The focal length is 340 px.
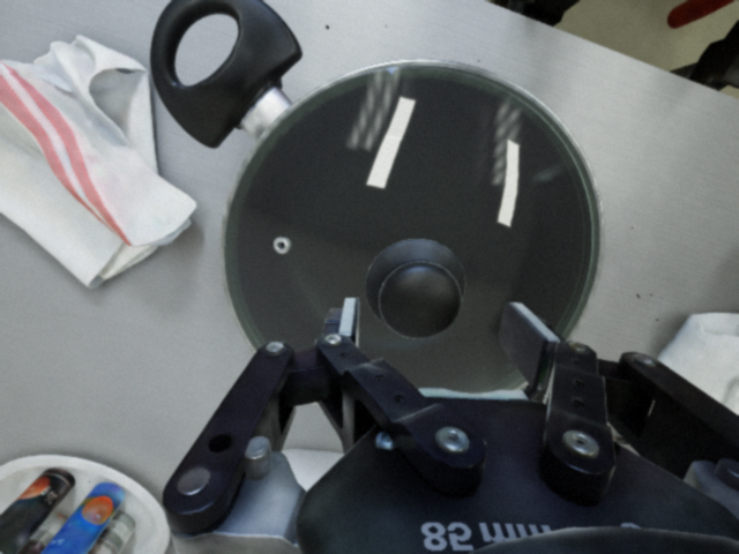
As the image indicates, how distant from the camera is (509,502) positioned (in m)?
0.065

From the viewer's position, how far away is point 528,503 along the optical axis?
65mm

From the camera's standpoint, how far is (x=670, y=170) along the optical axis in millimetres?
307

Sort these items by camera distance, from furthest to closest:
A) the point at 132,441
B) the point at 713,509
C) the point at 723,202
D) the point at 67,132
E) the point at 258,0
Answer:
the point at 132,441
the point at 723,202
the point at 67,132
the point at 258,0
the point at 713,509

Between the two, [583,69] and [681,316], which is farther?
[681,316]

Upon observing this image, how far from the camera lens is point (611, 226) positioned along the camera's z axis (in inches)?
12.79

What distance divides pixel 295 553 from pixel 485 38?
334 millimetres

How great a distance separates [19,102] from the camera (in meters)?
0.229

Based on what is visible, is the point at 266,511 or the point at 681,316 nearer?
the point at 266,511

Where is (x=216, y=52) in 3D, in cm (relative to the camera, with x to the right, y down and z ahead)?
(-12.2, -17.9, 27.3)

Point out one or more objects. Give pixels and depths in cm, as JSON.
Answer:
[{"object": "white striped towel", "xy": [71, 206], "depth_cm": 30.6}, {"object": "black shaker", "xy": [22, 517], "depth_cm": 37.0}, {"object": "blue shaker", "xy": [87, 536], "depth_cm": 38.2}, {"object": "black pot", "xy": [263, 47], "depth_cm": 18.2}]

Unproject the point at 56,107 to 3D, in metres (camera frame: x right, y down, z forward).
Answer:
(-0.220, -0.119, 0.241)

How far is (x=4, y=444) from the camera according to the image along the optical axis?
413 mm

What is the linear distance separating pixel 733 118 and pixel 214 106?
0.412 meters

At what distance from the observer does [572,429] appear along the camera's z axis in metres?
0.072

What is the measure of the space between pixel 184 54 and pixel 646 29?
137.9 centimetres

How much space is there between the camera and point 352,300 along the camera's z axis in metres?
0.153

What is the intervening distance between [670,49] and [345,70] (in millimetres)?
1344
